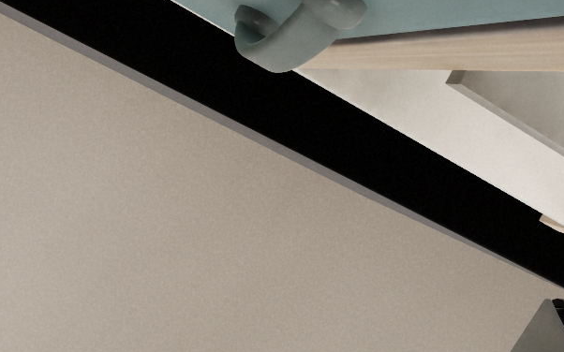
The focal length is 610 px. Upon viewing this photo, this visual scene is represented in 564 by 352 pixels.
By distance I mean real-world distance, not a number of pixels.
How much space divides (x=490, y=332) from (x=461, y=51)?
0.92m

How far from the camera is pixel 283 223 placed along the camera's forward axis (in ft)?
2.82

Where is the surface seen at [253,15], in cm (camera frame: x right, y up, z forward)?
(-1.2, 6.5, 24.9)

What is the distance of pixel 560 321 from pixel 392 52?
5.39 inches

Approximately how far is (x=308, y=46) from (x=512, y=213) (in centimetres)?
30.3

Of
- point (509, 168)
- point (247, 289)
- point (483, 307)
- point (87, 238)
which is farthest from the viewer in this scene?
point (483, 307)

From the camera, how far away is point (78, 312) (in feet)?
2.59

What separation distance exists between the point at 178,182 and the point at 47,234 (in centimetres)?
18.5

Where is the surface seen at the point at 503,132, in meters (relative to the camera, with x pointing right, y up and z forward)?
(0.135, 0.026, 0.395)

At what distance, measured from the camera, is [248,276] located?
857 mm

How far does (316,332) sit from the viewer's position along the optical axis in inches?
35.70

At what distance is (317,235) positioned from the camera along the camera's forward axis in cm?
87.9

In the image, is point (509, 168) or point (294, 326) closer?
point (509, 168)

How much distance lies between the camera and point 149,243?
2.637ft

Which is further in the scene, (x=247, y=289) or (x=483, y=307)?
(x=483, y=307)

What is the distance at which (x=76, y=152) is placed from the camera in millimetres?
753

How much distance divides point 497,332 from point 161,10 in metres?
0.85

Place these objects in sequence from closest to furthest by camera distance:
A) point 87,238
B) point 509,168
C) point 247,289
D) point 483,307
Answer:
point 509,168
point 87,238
point 247,289
point 483,307

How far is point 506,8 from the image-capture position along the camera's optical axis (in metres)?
0.14

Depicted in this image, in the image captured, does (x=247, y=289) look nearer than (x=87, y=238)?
No

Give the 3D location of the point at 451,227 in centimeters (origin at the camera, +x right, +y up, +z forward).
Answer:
(11.5, -3.6, 43.6)

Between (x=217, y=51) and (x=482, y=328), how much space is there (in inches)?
31.18

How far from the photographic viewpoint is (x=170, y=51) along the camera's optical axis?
35.3 cm
